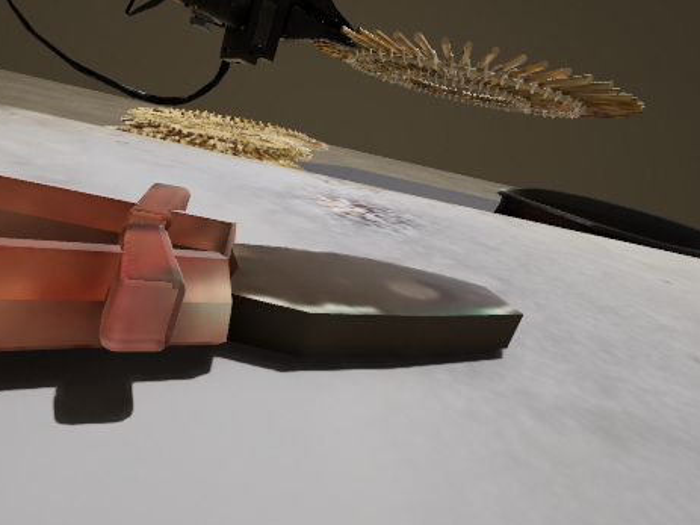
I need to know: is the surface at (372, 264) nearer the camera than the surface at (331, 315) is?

no

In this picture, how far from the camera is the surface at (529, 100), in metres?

roughly 0.422m

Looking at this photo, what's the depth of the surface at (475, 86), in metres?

roughly 0.393m

